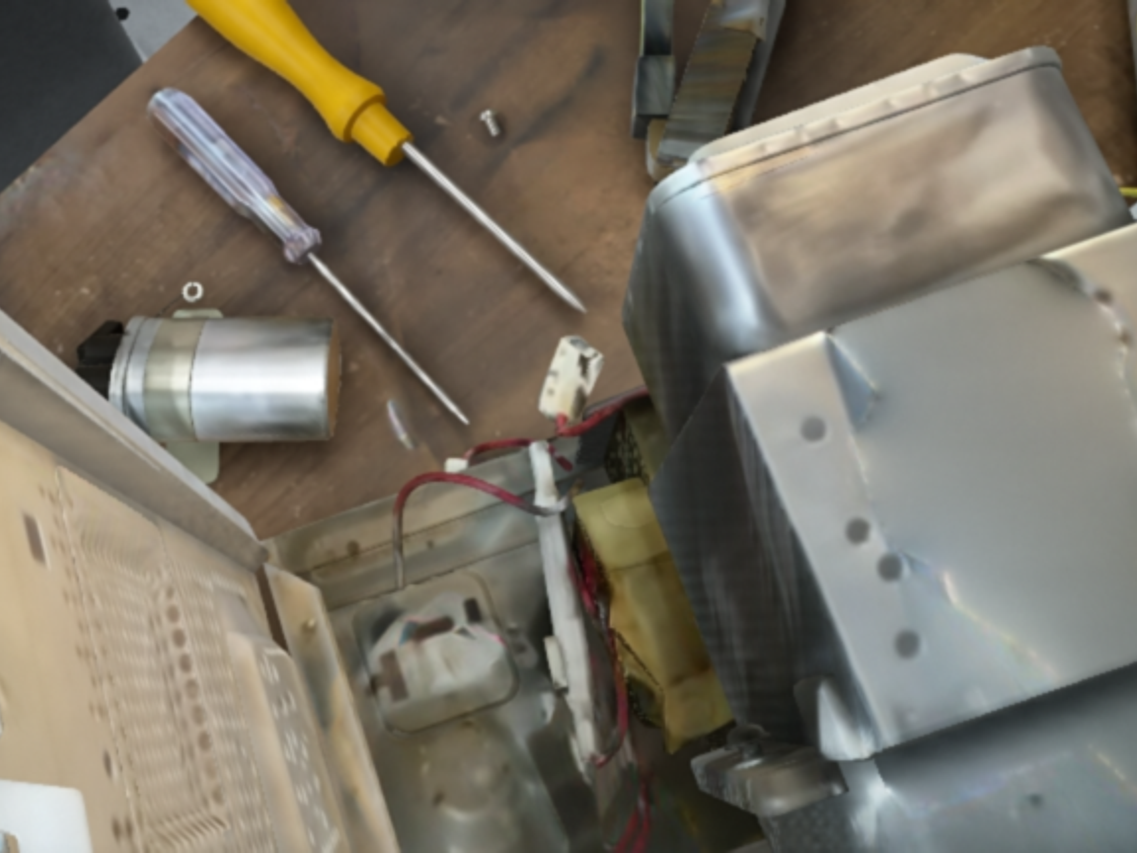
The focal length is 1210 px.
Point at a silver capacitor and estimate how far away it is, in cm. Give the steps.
Pixel: (198, 386)
Edges: (77, 352), (336, 416)
Apparent size = √((336 - 77)² + (416 - 352)²) = 267 px
True size ≈ 9.8 cm
Distance from the camera = focal length · true size / apparent size = 1210 · 9.8 / 267 = 44.4 cm
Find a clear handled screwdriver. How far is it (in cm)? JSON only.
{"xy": [220, 164], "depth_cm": 45.7}
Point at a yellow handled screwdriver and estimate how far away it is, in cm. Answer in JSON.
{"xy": [352, 99], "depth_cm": 45.2}
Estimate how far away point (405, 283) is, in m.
0.460
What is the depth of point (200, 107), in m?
0.472
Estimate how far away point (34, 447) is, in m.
0.214
